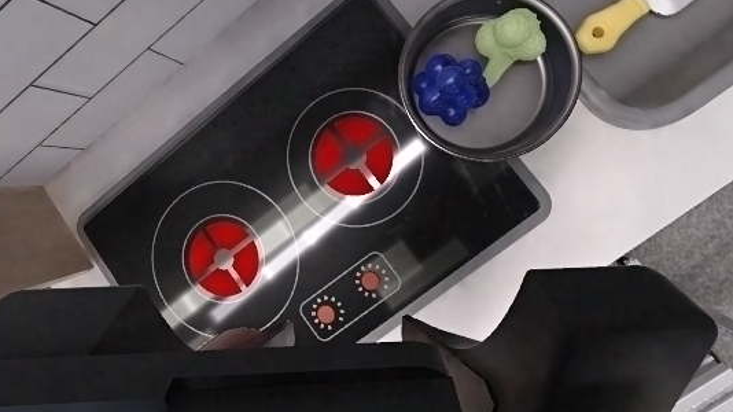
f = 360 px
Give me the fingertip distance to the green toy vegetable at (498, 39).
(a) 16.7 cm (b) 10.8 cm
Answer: (a)
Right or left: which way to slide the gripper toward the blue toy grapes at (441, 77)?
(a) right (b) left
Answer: (a)
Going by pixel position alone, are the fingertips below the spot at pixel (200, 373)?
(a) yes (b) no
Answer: (b)
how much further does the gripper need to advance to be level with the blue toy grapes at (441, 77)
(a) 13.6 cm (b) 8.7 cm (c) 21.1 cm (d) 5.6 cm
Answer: (b)
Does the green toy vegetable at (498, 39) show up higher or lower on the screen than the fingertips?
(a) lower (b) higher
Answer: (b)
